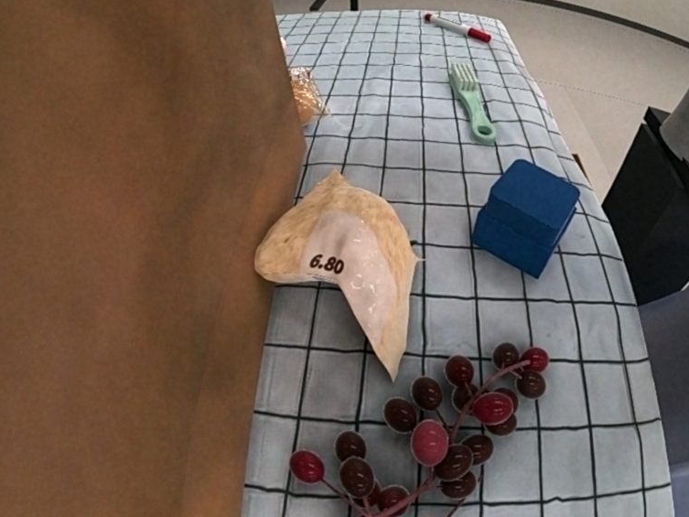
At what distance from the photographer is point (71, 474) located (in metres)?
0.087

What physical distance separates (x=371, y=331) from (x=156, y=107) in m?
0.168

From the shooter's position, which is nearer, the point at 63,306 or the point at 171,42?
the point at 63,306

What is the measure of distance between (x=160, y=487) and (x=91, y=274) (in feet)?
0.306

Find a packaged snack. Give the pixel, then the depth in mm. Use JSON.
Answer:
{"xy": [305, 235], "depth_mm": 260}

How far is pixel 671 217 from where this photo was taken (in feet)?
1.249

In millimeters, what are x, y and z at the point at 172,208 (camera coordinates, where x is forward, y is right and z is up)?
(150, -69, 21)

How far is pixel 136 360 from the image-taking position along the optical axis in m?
0.129

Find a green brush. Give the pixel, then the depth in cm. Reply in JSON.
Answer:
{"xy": [466, 93], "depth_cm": 43.4}

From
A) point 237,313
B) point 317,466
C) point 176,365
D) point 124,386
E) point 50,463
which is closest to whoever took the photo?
point 50,463

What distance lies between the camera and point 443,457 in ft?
0.580

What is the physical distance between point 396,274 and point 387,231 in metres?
0.029

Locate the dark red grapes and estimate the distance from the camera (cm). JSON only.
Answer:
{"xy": [500, 420], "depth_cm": 18.9}

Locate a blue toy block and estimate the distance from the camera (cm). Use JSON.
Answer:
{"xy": [536, 217], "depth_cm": 24.6}

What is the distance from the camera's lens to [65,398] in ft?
0.296

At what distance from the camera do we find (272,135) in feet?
0.994

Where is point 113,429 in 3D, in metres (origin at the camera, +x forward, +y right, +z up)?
(0.111, -0.080, -0.056)

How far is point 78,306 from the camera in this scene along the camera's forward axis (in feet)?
0.323

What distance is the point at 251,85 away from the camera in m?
0.239

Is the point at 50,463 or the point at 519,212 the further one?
the point at 519,212

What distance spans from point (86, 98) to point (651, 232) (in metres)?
0.569
